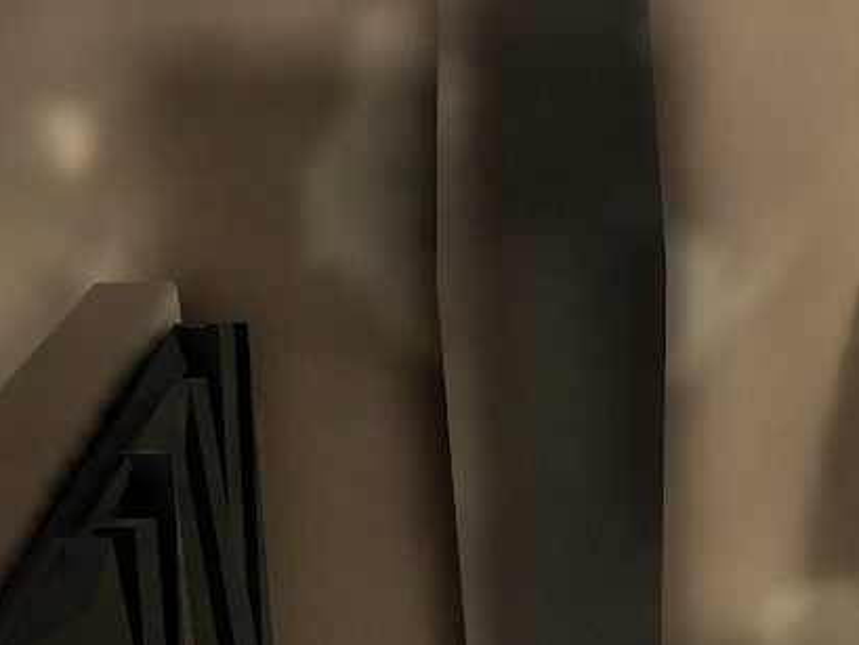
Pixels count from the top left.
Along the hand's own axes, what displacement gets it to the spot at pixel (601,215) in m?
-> Right by 0.001 m, up by 0.011 m and forward by 0.007 m
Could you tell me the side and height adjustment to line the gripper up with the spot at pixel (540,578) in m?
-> Left by 0.002 m and down by 0.009 m
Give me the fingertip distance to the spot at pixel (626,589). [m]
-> 0.013 m
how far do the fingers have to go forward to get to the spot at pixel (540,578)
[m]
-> 0.007 m
